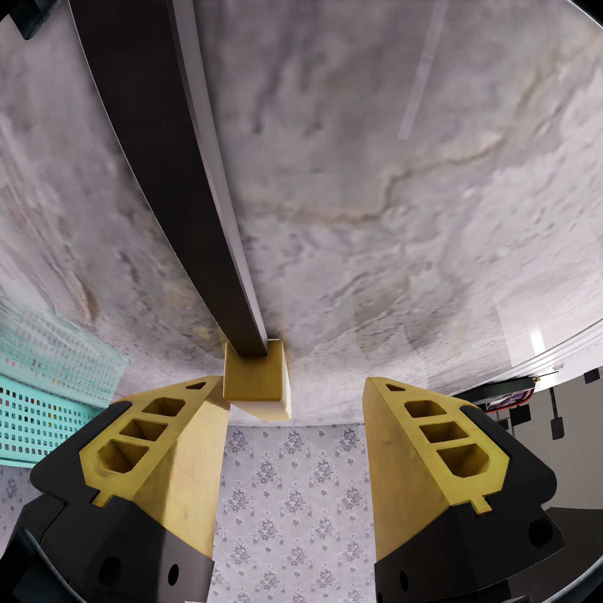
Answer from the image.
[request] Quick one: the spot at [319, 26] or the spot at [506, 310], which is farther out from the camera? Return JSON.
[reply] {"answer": "spot at [506, 310]"}
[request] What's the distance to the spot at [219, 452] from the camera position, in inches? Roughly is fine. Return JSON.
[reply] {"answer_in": 3}
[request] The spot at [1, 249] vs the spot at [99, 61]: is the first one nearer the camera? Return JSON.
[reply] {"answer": false}
